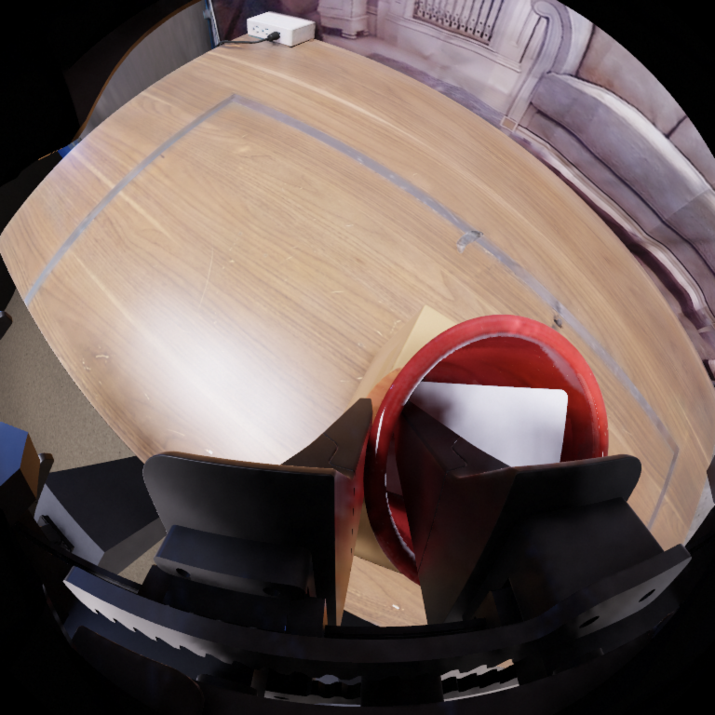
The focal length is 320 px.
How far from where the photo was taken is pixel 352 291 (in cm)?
35.1

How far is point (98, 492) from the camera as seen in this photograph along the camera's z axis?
347 mm

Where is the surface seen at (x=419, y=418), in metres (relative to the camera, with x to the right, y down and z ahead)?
(0.018, 0.017, 0.090)

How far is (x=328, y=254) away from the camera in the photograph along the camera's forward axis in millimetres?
355

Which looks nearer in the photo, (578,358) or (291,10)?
(578,358)

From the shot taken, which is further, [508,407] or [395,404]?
[508,407]

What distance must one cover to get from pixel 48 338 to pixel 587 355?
0.748 meters

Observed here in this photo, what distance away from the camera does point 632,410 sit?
1.260ft

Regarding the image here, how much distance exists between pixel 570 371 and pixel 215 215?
1.301ft

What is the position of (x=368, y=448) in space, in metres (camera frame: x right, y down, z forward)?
(0.003, 0.023, 0.081)

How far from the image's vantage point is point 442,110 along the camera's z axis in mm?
433

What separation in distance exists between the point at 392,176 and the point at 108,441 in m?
1.388

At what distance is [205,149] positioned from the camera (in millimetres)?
362

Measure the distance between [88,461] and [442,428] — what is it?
1.547 m

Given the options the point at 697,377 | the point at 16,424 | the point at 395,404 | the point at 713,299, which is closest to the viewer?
the point at 395,404

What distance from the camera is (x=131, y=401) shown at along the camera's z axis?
0.973 feet

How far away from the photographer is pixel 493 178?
1.362ft
